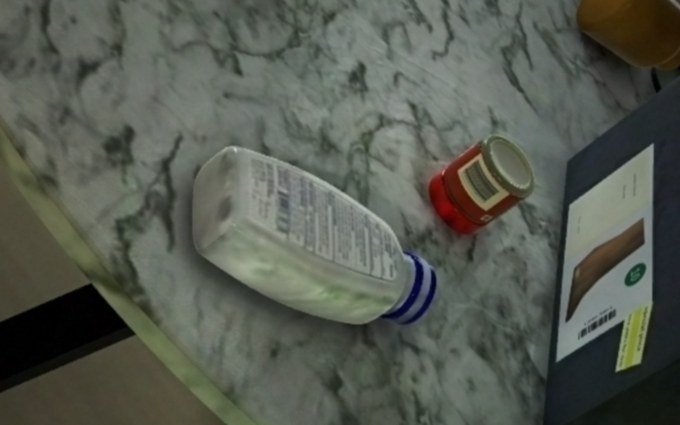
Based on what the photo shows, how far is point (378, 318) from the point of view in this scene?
748 mm

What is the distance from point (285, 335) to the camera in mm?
691

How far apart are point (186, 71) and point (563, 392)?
0.29 m

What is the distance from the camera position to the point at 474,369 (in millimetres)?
783

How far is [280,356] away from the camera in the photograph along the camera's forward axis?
2.232 ft

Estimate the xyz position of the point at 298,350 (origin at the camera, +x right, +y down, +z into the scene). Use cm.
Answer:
(-2.1, 7.0, 69.1)

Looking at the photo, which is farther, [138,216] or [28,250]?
[28,250]

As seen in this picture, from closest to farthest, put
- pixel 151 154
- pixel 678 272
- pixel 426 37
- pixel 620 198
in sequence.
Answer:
pixel 151 154, pixel 678 272, pixel 620 198, pixel 426 37

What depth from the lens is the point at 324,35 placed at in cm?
86.2

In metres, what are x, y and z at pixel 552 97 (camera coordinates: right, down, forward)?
(0.159, -0.086, 1.028)

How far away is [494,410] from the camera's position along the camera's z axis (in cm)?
77.5

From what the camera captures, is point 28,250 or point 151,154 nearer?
point 151,154

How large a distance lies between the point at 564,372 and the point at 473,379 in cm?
6.9

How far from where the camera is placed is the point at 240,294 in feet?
2.25

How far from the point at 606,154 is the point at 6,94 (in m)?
0.45

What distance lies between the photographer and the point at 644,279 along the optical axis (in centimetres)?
80.3

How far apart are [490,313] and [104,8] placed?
29.1cm

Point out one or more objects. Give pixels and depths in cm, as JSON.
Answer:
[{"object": "bottle", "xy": [274, 245], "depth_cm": 66.2}, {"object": "container", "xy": [480, 196], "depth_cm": 82.1}]
